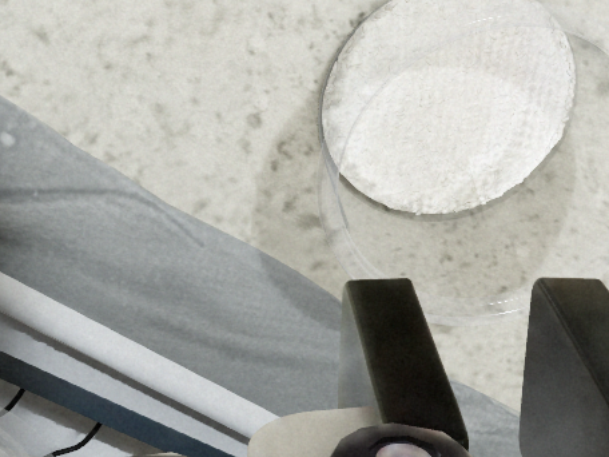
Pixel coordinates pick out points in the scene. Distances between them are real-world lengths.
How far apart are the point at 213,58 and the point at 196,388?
0.457 feet

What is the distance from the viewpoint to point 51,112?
0.645m

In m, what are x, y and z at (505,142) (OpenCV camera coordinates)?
(0.086, -0.037, 0.686)

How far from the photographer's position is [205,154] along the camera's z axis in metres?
0.669

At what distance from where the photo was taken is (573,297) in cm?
16.5

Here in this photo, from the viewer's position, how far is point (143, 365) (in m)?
0.651

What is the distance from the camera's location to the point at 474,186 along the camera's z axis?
0.695 meters

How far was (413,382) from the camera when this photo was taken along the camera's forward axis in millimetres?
145

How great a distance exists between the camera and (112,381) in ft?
2.221

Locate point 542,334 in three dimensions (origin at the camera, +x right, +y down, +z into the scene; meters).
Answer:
(0.025, 0.011, 0.167)

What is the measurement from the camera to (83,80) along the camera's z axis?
64.1 cm
